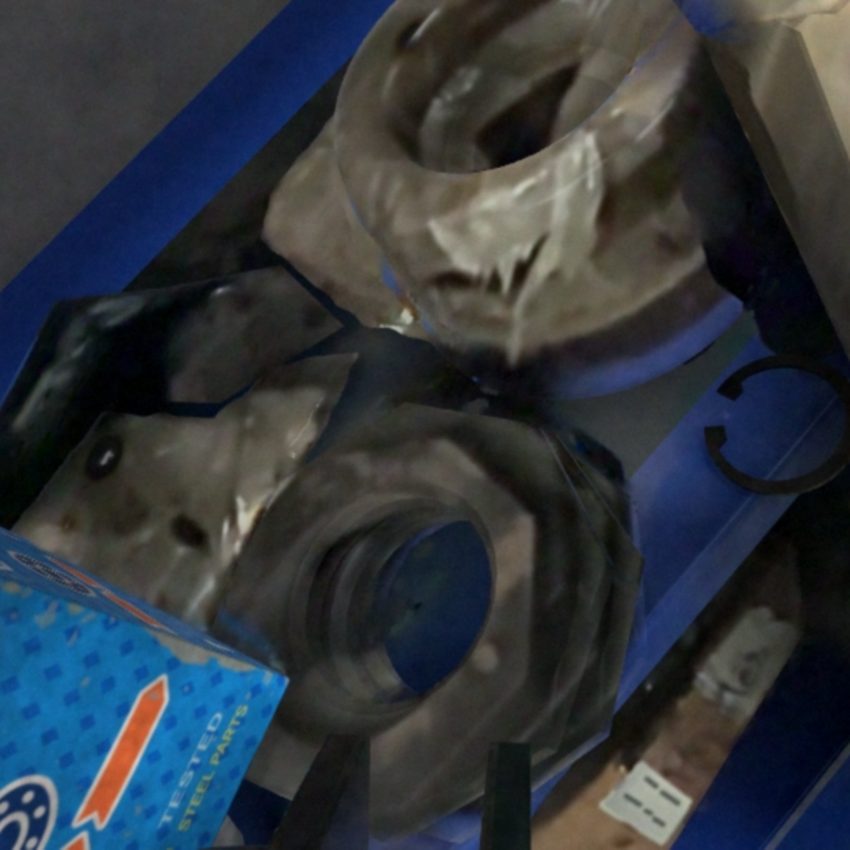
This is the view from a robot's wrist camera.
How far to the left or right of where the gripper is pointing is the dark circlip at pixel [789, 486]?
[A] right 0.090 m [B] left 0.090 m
[A] right 0.090 m
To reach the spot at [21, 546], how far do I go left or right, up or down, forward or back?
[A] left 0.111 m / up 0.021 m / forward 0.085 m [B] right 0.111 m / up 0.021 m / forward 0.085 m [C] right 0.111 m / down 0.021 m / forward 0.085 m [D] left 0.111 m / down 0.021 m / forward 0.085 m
[A] left 0.111 m / up 0.021 m / forward 0.085 m
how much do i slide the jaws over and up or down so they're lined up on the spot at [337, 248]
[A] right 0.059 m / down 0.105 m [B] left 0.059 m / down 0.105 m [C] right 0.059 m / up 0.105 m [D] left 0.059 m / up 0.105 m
[D] left 0.059 m / up 0.105 m
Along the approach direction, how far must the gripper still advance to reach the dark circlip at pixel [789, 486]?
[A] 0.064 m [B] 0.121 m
[B] 0.121 m
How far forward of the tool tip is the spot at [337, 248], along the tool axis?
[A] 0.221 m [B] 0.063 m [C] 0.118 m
[A] 0.221 m
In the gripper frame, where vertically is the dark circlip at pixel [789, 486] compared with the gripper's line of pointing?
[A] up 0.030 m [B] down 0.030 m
[A] up 0.030 m
